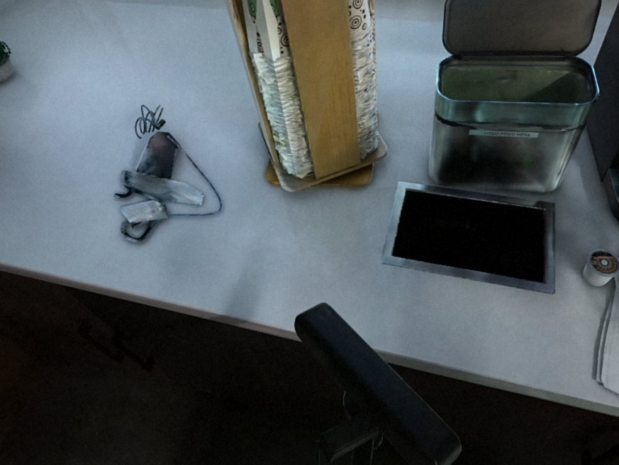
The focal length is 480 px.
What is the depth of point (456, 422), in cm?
99.7
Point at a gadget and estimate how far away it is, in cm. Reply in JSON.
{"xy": [154, 168], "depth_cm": 100.5}
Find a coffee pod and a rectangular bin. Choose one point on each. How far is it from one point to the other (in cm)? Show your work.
Coffee pod: pixel (597, 273), depth ≈ 74.8 cm
Rectangular bin: pixel (499, 57), depth ≈ 81.4 cm
Difference in the image plane ≈ 37.5 cm
Depth difference = 81.4 - 74.8 = 6.6 cm
Total distance = √(difference in the image plane² + depth difference²) = √(37.5² + 6.6²) = 38.1 cm
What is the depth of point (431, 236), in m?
1.030
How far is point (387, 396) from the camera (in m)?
0.391
